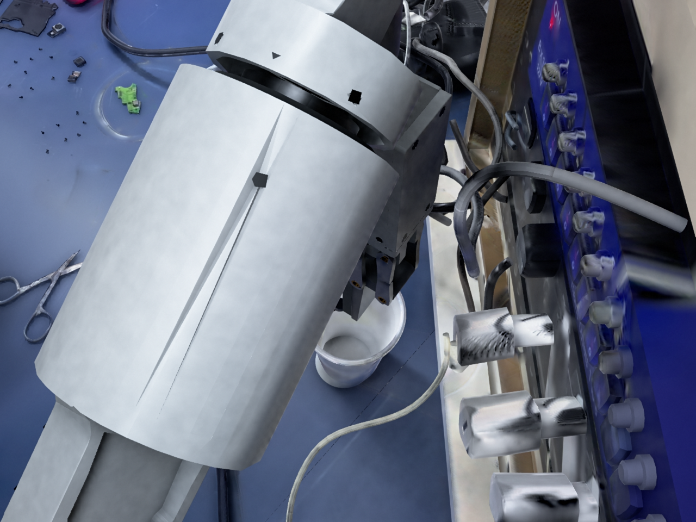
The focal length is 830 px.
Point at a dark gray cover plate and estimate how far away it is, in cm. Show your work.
Pixel: (38, 19)
Endpoints: (4, 10), (48, 20)
Size in the image = √((48 - 4)² + (20 - 10)²) = 45 px
True size ≈ 4.9 cm
Depth = focal length × true size / size in the image = 830 × 4.9 / 45 = 90.4 cm
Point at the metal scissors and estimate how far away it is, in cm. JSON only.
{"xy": [53, 278], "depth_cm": 69.0}
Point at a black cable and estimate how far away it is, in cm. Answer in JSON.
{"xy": [107, 6], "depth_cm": 83.9}
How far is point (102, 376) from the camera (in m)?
0.21
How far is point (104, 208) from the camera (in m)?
0.73
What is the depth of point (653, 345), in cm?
37.8
